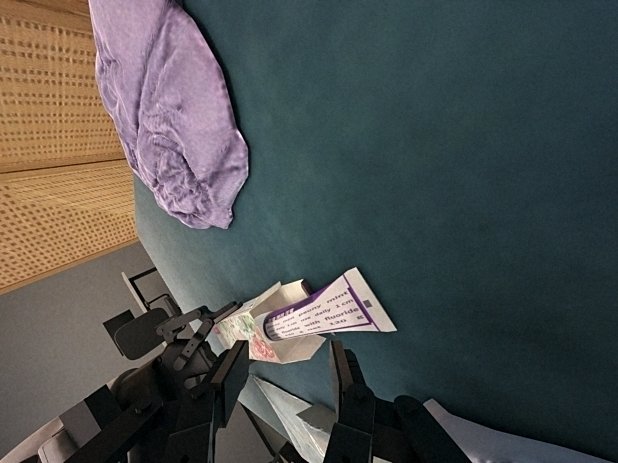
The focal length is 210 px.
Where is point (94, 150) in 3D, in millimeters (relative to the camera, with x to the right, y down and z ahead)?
(-700, -264, 691)

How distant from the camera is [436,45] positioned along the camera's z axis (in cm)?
8.2

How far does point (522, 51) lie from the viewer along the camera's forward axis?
69mm

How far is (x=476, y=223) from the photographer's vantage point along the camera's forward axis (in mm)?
95

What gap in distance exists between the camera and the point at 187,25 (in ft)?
0.489

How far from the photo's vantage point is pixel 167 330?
0.277 m

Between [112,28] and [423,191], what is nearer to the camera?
[423,191]

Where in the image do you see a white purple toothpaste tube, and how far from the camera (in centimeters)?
[337, 298], 16.2 centimeters

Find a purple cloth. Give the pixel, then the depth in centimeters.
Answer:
(186, 178), 19.2 centimeters

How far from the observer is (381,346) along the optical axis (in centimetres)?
16.6

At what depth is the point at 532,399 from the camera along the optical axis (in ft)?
0.358

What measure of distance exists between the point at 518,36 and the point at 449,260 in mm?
88

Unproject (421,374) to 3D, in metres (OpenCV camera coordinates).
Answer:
(0.080, 0.102, 0.151)

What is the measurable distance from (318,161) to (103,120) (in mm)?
854

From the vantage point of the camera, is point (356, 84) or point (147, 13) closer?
point (356, 84)

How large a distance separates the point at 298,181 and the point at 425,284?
0.348ft

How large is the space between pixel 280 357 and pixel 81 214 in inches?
41.77

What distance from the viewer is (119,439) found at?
2.79 inches

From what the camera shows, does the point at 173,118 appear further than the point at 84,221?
No
